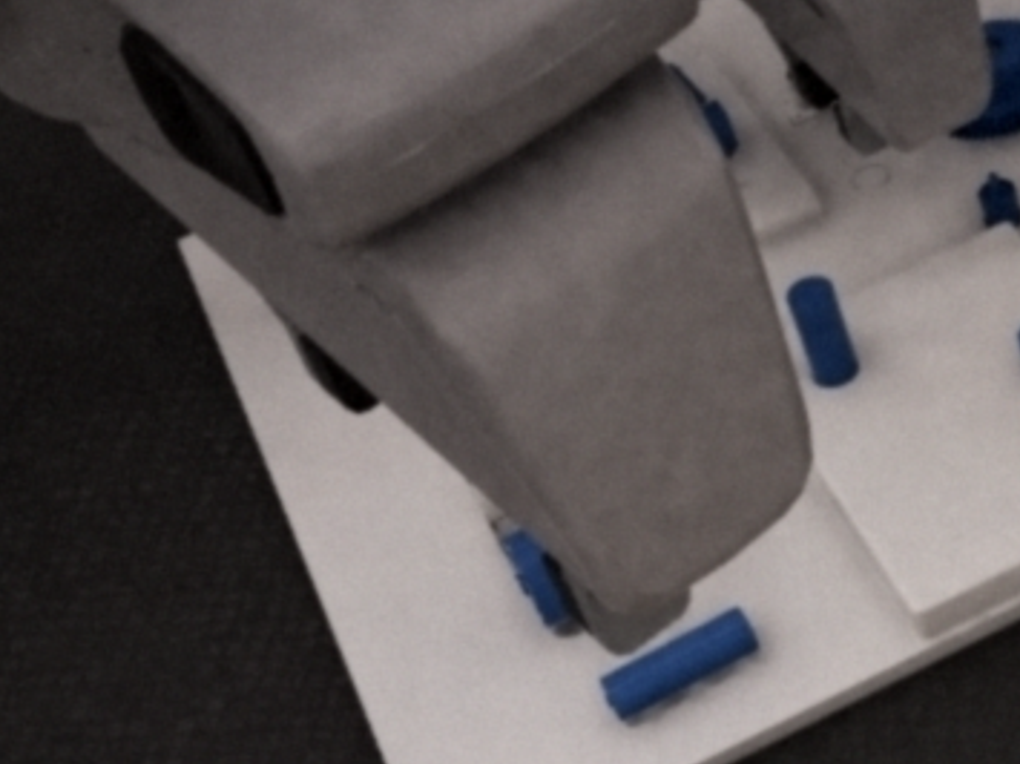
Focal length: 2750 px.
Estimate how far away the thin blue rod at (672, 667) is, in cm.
85.5
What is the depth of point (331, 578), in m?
0.94
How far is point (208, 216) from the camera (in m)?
0.48
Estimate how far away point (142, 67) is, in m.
0.36
